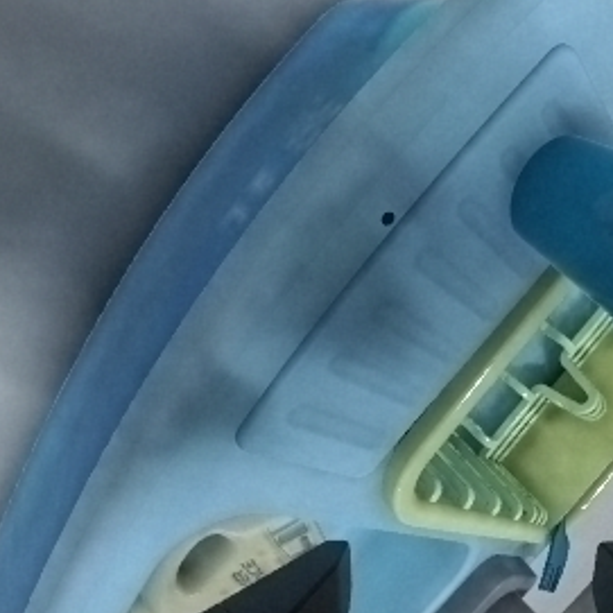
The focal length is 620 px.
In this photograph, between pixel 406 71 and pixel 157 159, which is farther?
pixel 157 159

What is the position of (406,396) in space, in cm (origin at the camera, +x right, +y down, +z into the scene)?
(2.7, 2.4, 16.2)

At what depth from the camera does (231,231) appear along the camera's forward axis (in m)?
0.160

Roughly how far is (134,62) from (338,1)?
71mm

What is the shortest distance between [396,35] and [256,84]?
0.064m

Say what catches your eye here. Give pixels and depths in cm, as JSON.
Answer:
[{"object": "blue toy sink", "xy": [308, 426], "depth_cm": 14.7}]

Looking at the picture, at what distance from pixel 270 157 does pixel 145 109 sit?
5.3 centimetres

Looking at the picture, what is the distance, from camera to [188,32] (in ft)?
0.598

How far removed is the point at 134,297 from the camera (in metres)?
0.192

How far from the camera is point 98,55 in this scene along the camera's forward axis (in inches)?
6.78

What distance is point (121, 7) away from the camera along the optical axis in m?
0.168

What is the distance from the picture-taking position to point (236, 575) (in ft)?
0.735

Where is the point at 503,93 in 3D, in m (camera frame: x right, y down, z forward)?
(0.040, -0.048, 0.125)

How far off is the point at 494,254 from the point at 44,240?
5.50 inches

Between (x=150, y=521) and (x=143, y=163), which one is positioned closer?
(x=150, y=521)

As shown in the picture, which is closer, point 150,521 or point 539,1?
point 539,1

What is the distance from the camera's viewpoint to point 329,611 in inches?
3.25

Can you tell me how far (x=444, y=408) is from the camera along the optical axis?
0.168 meters
